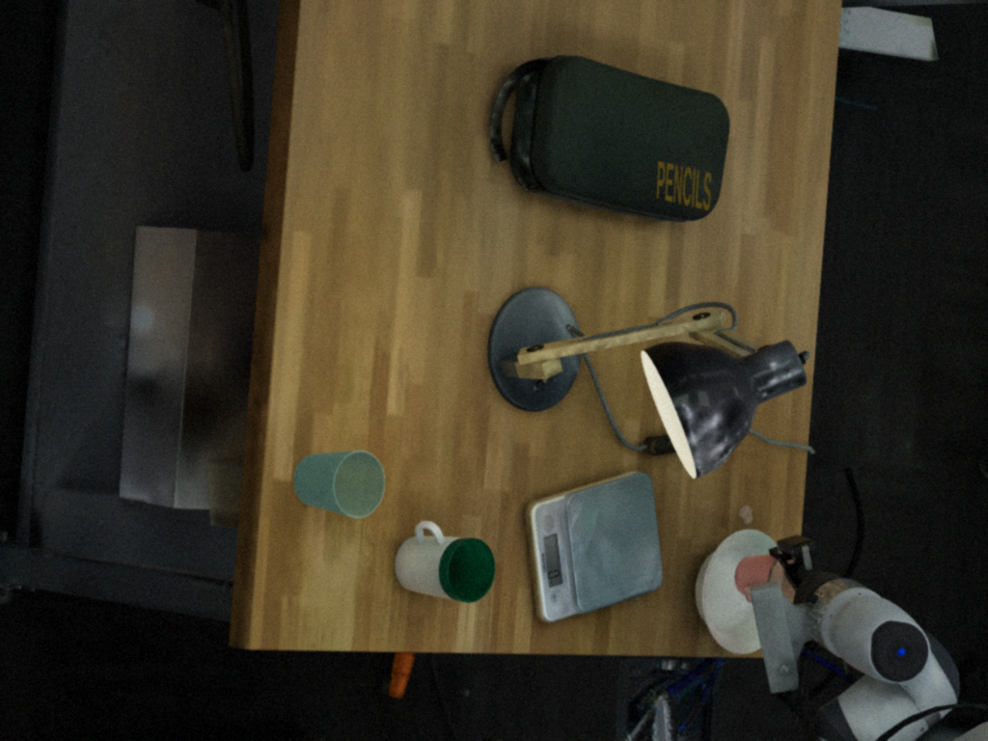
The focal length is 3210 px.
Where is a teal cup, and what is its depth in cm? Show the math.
Pixel: (351, 492)
Opposite edges: (294, 484), (384, 484)
Apparent span = 384 - 294 = 90 px
Physical span ~ 10.3 cm
Depth = focal length * physical span / apparent span = 3210 * 10.3 / 90 = 367.4 cm
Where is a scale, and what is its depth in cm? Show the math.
Pixel: (609, 535)
Opposite edges: (578, 487), (609, 605)
Apparent span = sqrt((609 - 578)**2 + (605 - 487)**2) = 122 px
Physical span ~ 15.6 cm
Depth = focal length * physical span / apparent span = 3210 * 15.6 / 122 = 410.5 cm
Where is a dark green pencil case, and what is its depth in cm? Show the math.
Pixel: (678, 155)
Opposite edges: (591, 208), (626, 70)
Apparent span = sqrt((626 - 591)**2 + (208 - 70)**2) = 142 px
Physical span ~ 17.0 cm
Depth = focal length * physical span / apparent span = 3210 * 17.0 / 142 = 384.3 cm
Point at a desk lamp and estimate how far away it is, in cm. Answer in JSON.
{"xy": [698, 415], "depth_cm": 338.9}
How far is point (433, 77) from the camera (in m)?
3.753
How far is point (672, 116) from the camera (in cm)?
391.5
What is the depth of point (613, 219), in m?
3.959
